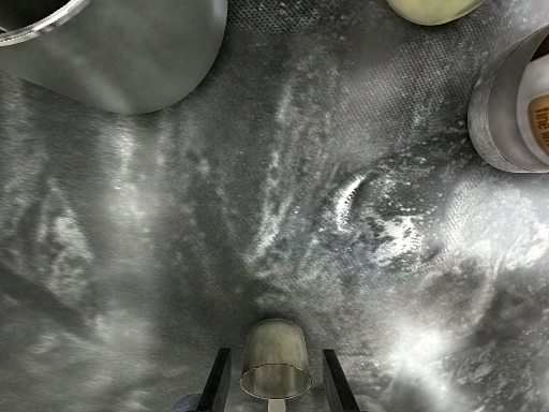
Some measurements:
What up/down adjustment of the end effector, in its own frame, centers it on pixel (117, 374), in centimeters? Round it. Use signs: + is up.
-3

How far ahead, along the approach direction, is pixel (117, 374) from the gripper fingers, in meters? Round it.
0.03

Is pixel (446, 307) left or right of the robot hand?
right

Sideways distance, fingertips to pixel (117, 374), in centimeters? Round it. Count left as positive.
+12

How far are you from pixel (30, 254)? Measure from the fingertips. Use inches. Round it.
7

